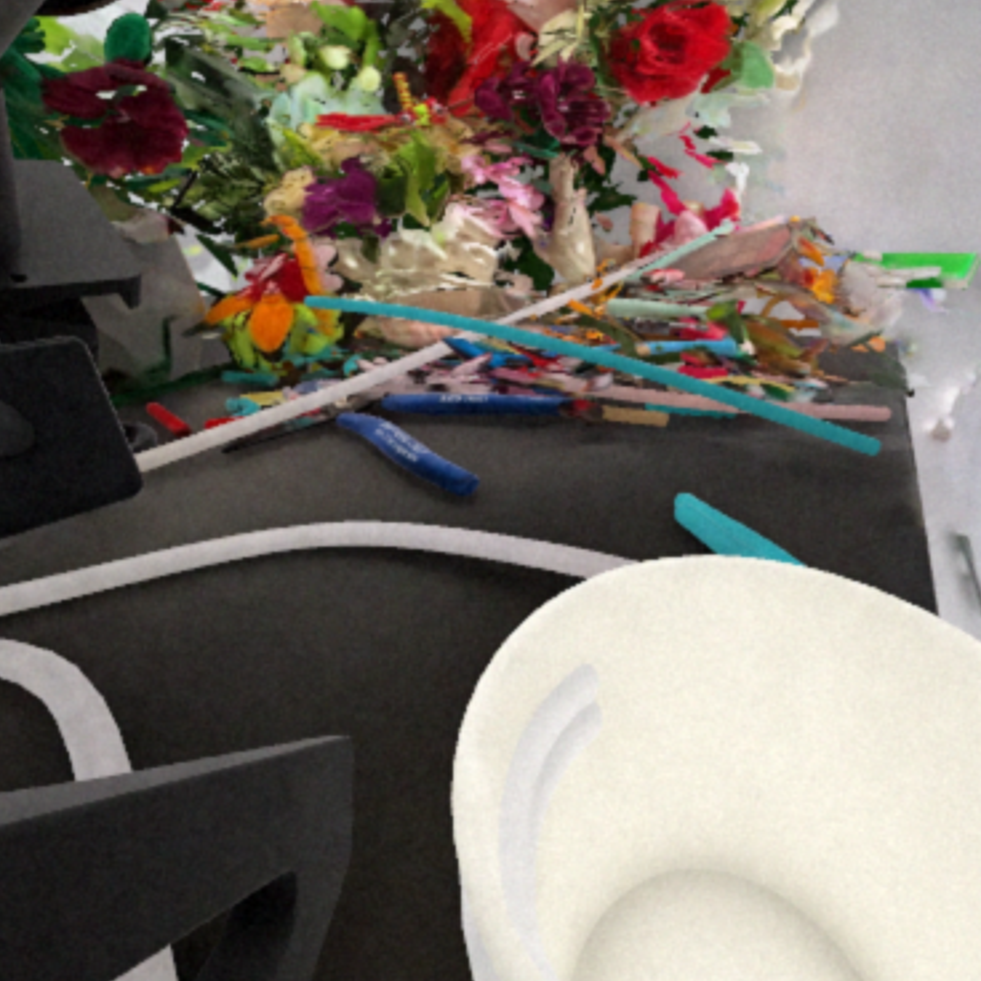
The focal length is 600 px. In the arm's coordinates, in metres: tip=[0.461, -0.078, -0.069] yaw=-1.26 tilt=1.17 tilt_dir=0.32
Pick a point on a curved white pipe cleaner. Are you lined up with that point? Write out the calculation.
Curved white pipe cleaner: pixel (97, 739)
Where the gripper would land if it went straight down: (658, 947)
Offset right in the image ≈ -0.092 m
Offset up in the image ≈ 0.025 m
Image right, in the arm's axes = (cos(yaw), sin(yaw)) = (cos(-1.26), sin(-1.26)) = (0.306, -0.952)
Image up, in the arm's axes = (-sin(yaw), cos(yaw)) = (0.952, 0.306)
Move = offset right * image right + offset up * image up = -0.092 * (0.306, -0.952) + 0.025 * (0.952, 0.306) = (-0.004, 0.095) m
Target = tip + move = (0.461, -0.078) + (-0.004, 0.095) = (0.457, 0.017) m
Length of the move = sqrt((-0.004)^2 + 0.095^2) = 0.095 m
Lined up (within 0.02 m)? 0.095 >= 0.02, so no
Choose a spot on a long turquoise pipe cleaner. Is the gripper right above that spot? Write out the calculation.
Long turquoise pipe cleaner: pixel (683, 382)
Where the gripper would land if it went straight down: (658, 947)
Offset right in the image ≈ 0.035 m
Offset up in the image ≈ 0.179 m
Image right, in the arm's axes = (cos(yaw), sin(yaw)) = (cos(-1.26), sin(-1.26)) = (0.306, -0.952)
Image up, in the arm's axes = (-sin(yaw), cos(yaw)) = (0.952, 0.306)
Move = offset right * image right + offset up * image up = 0.035 * (0.306, -0.952) + 0.179 * (0.952, 0.306) = (0.181, 0.021) m
Target = tip + move = (0.461, -0.078) + (0.181, 0.021) = (0.642, -0.057) m
Length of the move = sqrt(0.181^2 + 0.021^2) = 0.182 m
Lined up (within 0.02 m)? 0.182 >= 0.02, so no
